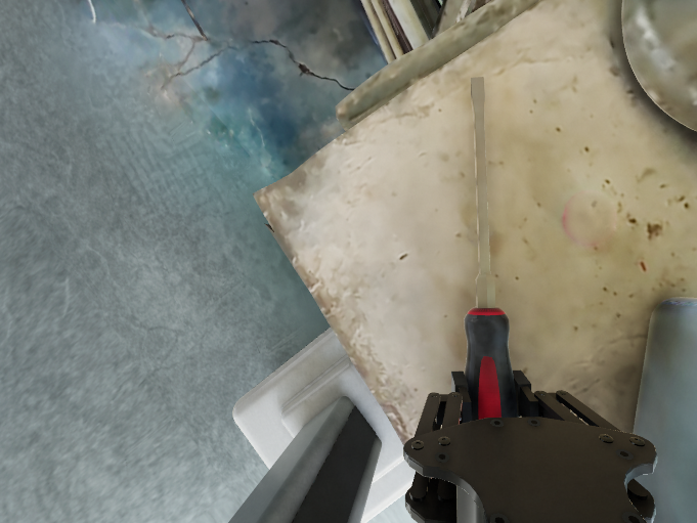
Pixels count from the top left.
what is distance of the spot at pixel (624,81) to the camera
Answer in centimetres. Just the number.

19.1

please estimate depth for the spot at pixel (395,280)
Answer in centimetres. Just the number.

24.1

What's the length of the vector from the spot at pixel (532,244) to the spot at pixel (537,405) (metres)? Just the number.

0.118

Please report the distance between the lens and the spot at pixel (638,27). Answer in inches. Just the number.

6.6

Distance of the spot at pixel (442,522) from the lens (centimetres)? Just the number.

10.7

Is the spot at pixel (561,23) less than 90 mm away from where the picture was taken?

No.

